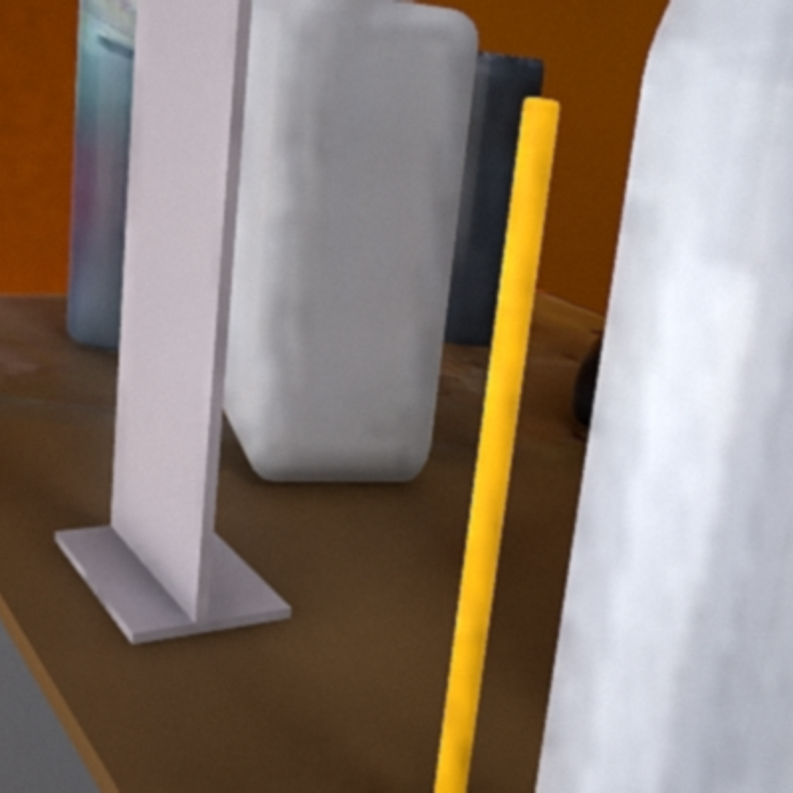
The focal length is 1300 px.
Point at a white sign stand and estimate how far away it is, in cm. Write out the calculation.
Position in the image: (195, 153)
Edges: (136, 13), (177, 636)
Span in pixels = √((177 − 136)² + (636 − 13)²) = 624 px
Real span ≈ 15.3 cm
Depth = focal length × real span / span in pixels = 1300 × 15.3 / 624 = 31.9 cm
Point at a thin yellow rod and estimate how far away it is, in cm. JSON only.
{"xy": [456, 742], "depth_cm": 24.3}
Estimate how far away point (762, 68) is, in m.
0.13
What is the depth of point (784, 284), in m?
0.14
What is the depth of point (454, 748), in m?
0.24
